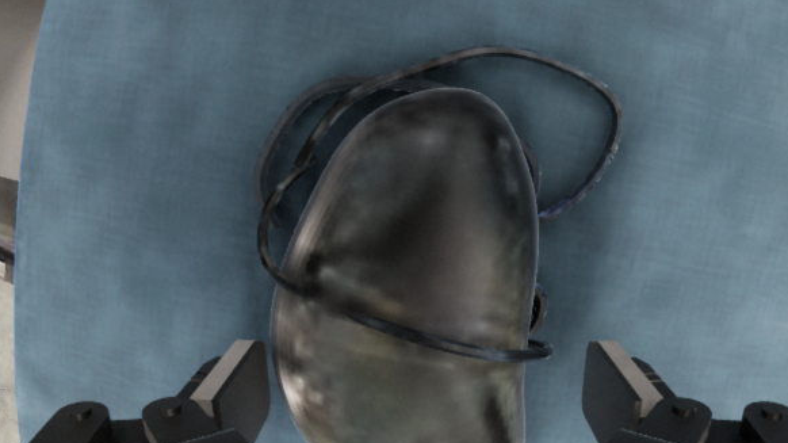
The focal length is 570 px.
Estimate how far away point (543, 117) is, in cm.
15.4
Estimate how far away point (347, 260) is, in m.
0.12
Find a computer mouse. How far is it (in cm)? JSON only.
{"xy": [397, 249], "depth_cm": 12.3}
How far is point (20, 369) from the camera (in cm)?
16.4
